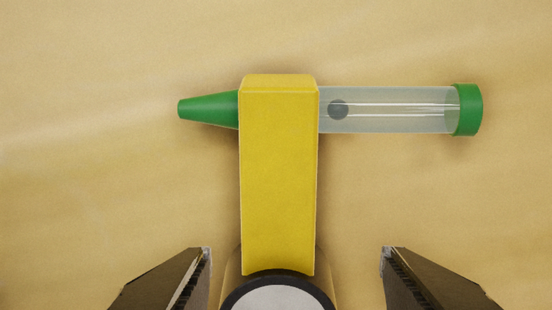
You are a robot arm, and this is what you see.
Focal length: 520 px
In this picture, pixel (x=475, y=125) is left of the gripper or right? Right, judging by the image.
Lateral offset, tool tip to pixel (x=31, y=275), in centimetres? Something like 6.0 cm to the left.
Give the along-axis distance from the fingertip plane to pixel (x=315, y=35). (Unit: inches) Estimated 1.3 in.
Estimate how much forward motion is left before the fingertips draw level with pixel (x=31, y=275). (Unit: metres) 0.024 m along the approach axis.
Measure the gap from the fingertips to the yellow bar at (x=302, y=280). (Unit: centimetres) That's about 1.3 cm.
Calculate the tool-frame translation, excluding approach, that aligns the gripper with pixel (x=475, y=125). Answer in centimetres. The gripper should go 3.2 cm to the right and 1.7 cm up.
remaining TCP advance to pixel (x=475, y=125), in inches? 0.6 in in the pointing direction.
